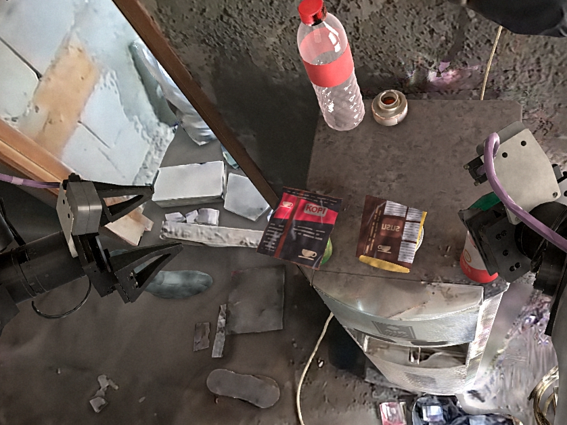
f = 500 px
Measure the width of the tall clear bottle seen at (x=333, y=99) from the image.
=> Around 6.2 centimeters
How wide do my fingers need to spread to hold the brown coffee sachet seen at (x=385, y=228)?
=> Around 7.1 centimeters
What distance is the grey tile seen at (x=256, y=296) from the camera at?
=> Around 191.0 centimeters
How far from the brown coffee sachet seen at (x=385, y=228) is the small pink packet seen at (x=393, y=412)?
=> Around 117.6 centimeters
